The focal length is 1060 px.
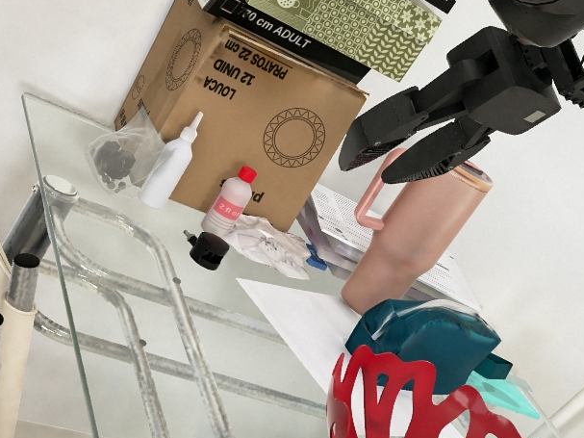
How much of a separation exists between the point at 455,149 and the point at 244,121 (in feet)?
2.14

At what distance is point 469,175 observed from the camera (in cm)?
142.3

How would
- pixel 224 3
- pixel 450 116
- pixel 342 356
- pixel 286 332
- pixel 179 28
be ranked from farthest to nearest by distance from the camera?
1. pixel 179 28
2. pixel 224 3
3. pixel 286 332
4. pixel 342 356
5. pixel 450 116

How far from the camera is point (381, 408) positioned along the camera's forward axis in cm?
111.1

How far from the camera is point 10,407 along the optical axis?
3.059 feet

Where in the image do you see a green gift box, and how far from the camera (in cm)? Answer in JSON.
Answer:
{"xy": [353, 3], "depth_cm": 144.0}

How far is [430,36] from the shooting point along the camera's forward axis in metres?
1.49

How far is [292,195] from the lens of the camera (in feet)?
5.11

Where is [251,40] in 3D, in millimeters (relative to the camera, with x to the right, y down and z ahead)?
(-54, -237, 1417)

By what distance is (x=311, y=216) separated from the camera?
166.4 centimetres

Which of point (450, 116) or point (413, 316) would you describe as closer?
point (450, 116)

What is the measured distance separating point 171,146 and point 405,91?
0.66m

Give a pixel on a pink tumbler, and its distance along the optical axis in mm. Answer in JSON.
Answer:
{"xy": [447, 197], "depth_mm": 1434}

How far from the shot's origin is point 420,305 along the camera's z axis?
4.395ft

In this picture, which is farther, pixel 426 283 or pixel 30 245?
pixel 426 283

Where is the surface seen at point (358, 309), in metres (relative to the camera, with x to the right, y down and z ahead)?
(0.095, 0.129, 1.505)

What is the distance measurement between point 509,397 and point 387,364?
0.49 metres

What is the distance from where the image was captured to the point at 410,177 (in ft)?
2.91

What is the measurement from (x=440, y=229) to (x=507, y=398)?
28.1 centimetres
